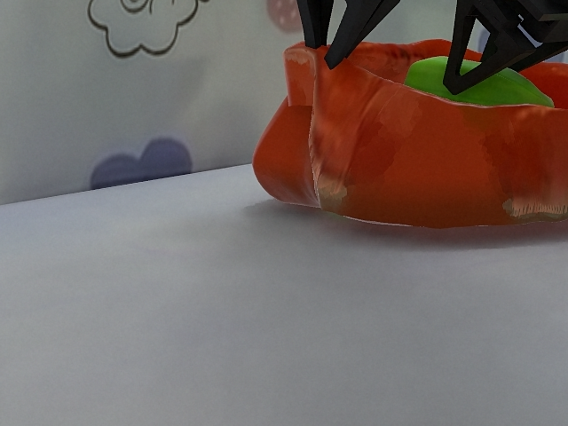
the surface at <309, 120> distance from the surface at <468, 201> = 14 centimeters
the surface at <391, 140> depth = 63 centimeters
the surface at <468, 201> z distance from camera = 61 centimeters
